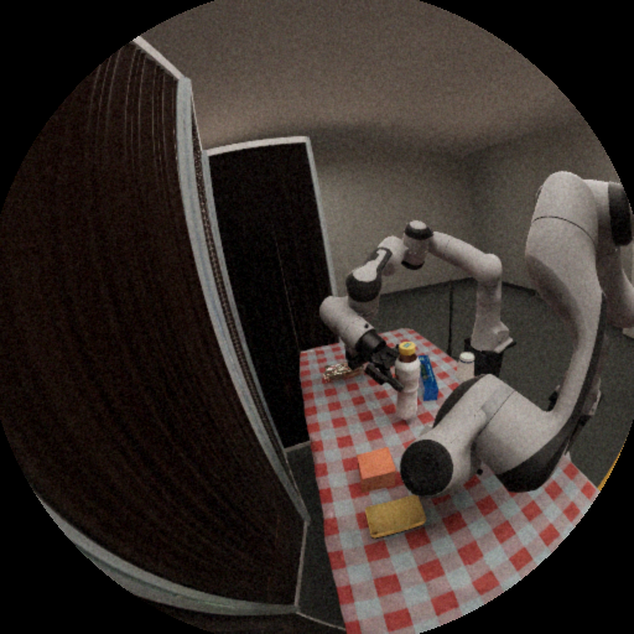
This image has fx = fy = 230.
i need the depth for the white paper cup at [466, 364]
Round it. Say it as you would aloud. Sixty-five centimetres.
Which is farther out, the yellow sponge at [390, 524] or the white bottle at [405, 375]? The white bottle.
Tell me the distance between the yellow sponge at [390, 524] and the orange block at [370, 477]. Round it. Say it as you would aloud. Eleven centimetres.
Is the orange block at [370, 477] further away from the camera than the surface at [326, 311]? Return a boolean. False
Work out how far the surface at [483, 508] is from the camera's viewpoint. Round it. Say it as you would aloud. Twenty-six centimetres.
